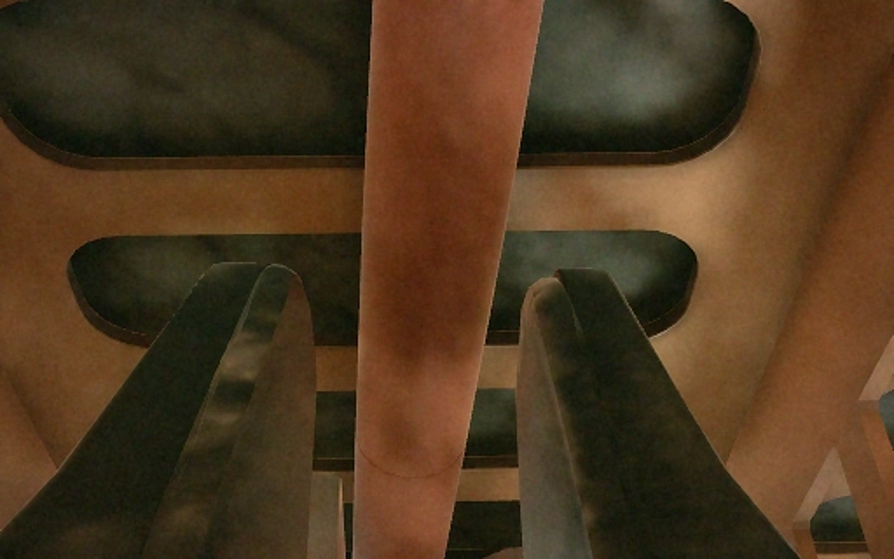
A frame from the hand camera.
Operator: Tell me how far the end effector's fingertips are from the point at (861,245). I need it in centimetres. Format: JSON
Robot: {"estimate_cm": 3.8}
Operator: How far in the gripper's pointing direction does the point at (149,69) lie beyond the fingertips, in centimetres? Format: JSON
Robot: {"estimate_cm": 1.4}
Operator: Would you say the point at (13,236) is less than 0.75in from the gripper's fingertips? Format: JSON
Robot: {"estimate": false}
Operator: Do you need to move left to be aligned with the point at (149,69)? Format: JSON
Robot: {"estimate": true}
